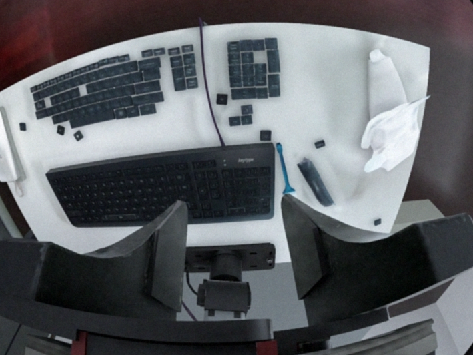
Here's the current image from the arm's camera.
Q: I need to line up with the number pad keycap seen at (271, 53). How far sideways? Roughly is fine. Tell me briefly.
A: Close to 0.07 m to the right.
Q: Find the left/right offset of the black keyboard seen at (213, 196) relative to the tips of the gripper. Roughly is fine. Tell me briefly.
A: 0.02 m to the left.
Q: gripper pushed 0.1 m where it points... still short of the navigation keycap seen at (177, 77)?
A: yes
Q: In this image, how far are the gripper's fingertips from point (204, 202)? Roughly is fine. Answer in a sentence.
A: Distance is 0.26 m.
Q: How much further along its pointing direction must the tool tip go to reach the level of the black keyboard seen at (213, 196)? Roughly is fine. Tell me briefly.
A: 0.14 m more.
